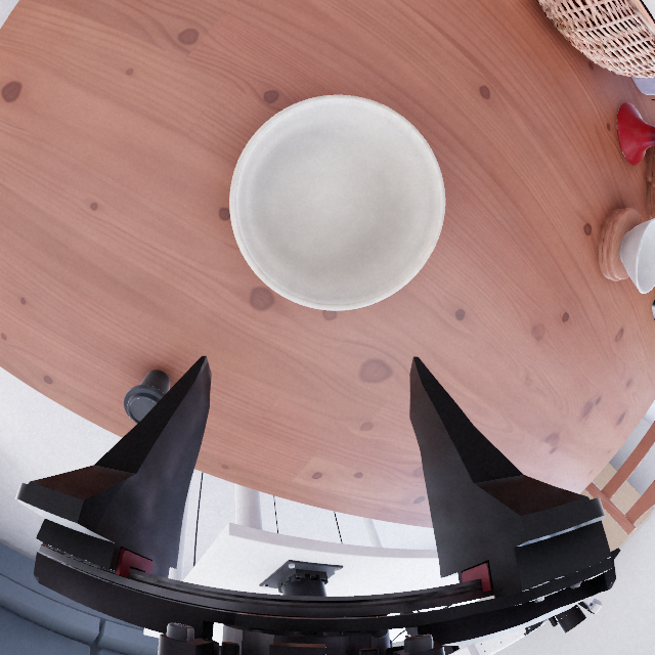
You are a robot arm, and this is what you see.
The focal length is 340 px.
Q: How far back from the lens is the red glass footed bowl at x=634, y=129 (cm)?
A: about 21.7 centimetres
Q: How far back from the lens is the chair at x=640, y=450 (cm)?
A: about 57.7 centimetres
Q: How far back from the lens is the cream bowl at x=349, y=235 (cm)?
A: about 22.4 centimetres
